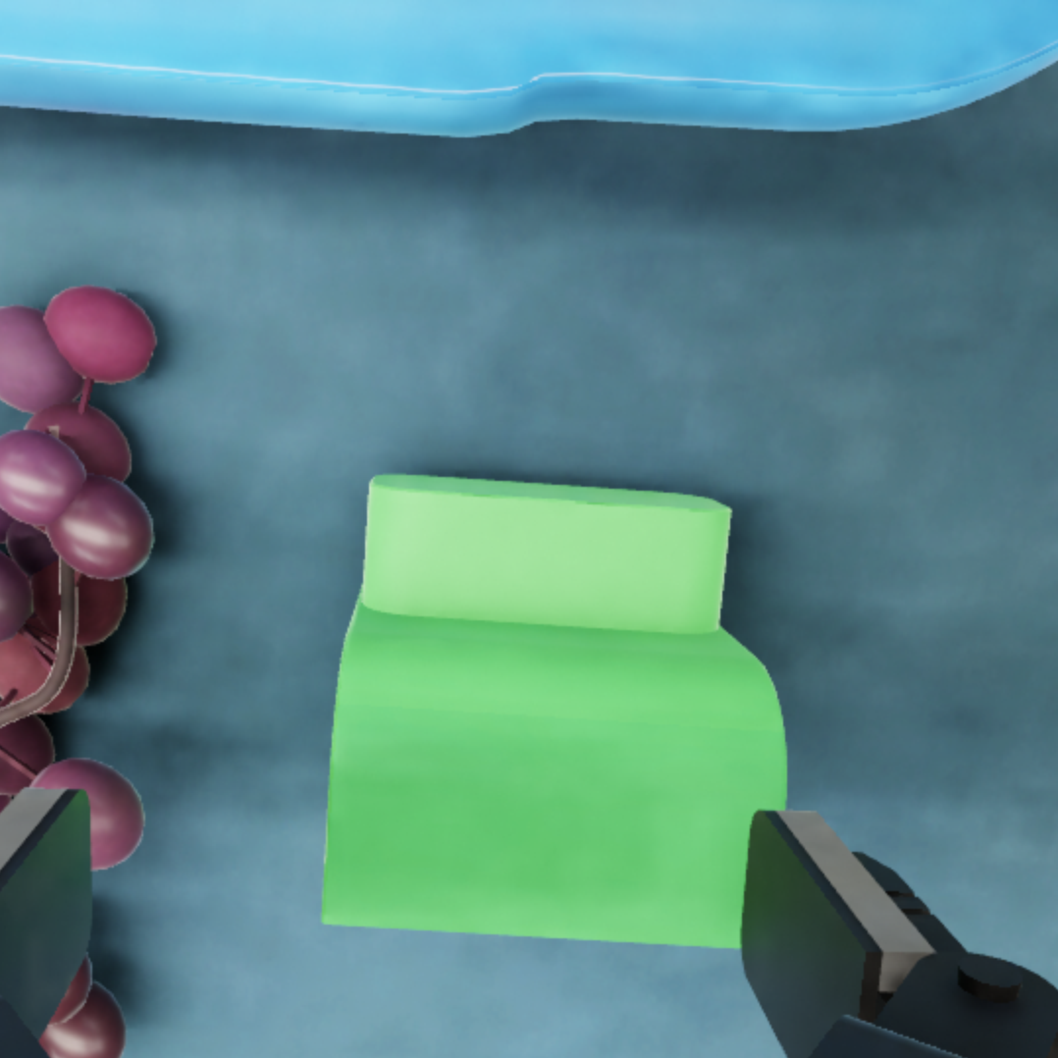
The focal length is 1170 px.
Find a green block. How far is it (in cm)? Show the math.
Location: (540, 646)
Endpoints: (548, 937), (575, 487)
Size in the image = √((575 - 548)² + (937 - 487)²) = 451 px
Real size ≈ 6.9 cm
Distance from the camera = focal length · real size / size in the image = 1170 · 6.9 / 451 = 17.9 cm
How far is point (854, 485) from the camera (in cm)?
21.8
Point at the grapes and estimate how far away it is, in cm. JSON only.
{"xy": [81, 542], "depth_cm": 19.3}
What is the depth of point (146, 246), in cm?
20.9
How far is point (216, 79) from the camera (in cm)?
11.0
